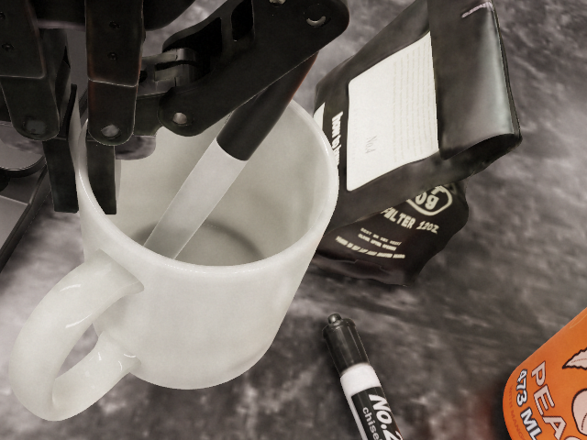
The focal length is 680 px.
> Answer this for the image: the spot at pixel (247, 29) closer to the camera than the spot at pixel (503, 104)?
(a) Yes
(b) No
a
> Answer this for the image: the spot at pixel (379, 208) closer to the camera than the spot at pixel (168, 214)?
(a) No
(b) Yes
a
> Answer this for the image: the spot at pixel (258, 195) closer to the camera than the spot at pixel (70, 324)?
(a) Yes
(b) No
b
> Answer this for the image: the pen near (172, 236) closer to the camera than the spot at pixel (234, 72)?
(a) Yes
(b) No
b
